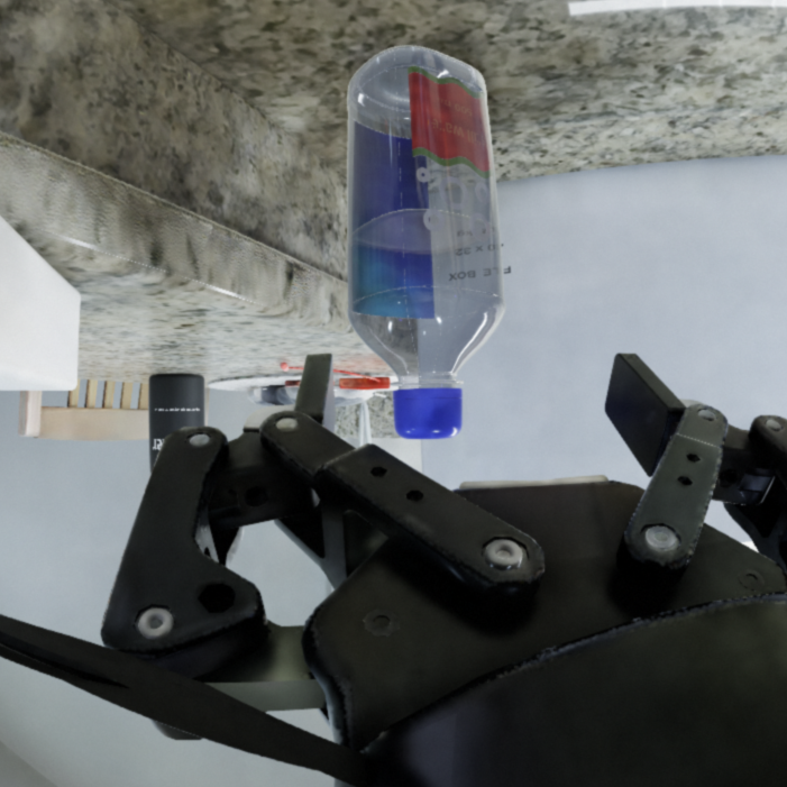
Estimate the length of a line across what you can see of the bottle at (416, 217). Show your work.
Real size ≈ 6.8 cm
Edges: (347, 217), (499, 217)
Size in the image = 499 - 347 = 152 px
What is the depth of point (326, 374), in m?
0.14
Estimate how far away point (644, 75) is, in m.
0.23
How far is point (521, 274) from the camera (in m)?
0.36
